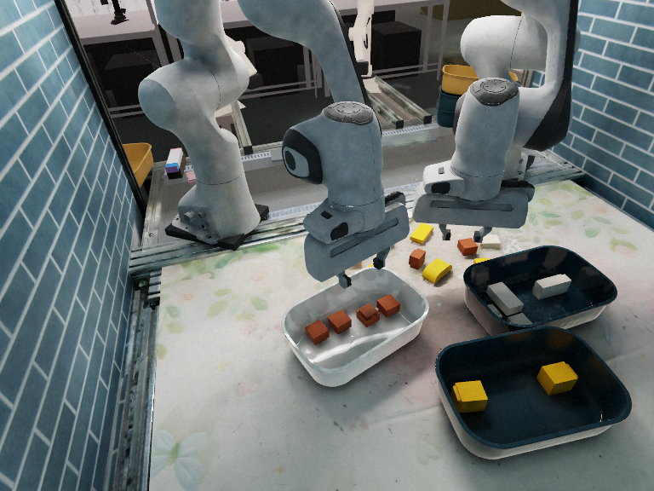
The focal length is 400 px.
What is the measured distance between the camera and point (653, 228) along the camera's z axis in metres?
0.970

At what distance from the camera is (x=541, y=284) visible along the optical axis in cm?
75.4

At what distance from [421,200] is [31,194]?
601 mm

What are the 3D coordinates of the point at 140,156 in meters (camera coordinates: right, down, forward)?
(-0.626, -0.298, 1.330)

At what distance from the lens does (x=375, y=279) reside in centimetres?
78.4

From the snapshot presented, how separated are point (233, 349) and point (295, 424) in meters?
0.187

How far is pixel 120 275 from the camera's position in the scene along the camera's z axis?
83.9 cm

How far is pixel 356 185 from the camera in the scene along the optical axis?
56.9cm

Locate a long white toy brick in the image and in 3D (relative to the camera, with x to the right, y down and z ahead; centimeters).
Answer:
(510, 305), at (33.6, 11.0, 72.8)

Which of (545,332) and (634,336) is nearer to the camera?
(545,332)

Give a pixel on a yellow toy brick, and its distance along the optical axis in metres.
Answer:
[562,378], 0.599 metres

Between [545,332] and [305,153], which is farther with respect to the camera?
[545,332]

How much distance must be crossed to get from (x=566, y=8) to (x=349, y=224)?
463 millimetres

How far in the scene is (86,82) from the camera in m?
0.904

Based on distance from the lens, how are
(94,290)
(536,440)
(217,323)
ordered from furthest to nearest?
(217,323)
(94,290)
(536,440)

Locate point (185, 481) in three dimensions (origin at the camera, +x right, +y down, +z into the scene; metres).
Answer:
(-0.196, 0.325, 0.547)

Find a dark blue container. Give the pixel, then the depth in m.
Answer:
(558, 418), 0.585 m

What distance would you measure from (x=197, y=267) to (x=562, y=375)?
2.404 feet

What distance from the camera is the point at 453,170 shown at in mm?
674

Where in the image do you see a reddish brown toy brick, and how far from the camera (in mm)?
(389, 304), 745 mm

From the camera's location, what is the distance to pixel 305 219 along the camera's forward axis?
619 mm
